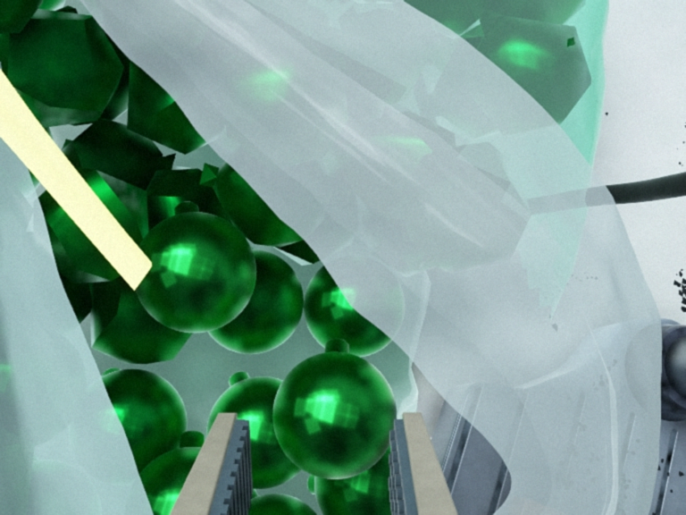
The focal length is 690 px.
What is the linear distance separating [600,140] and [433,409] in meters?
0.15

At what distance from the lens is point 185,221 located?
0.686ft

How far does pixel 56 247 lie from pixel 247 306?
6.3cm

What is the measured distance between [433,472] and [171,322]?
10.4cm

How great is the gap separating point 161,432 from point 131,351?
0.094 ft

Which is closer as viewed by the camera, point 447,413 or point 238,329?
point 238,329

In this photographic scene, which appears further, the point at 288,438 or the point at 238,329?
the point at 238,329

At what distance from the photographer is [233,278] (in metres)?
0.21

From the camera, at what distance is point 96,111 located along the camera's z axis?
219mm

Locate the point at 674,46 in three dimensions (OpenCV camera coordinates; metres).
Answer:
(0.169, -0.107, 0.352)

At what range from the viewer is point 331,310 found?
0.24m

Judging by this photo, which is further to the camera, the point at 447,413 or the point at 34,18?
the point at 447,413

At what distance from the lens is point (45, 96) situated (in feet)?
0.68

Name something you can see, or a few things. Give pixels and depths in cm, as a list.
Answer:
- green bauble (331, 409): 19.6 cm

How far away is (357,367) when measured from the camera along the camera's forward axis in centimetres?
20.6

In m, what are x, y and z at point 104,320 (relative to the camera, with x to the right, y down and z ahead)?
(-0.078, 0.021, 0.227)

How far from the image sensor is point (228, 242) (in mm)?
209

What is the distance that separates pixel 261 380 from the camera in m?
0.24
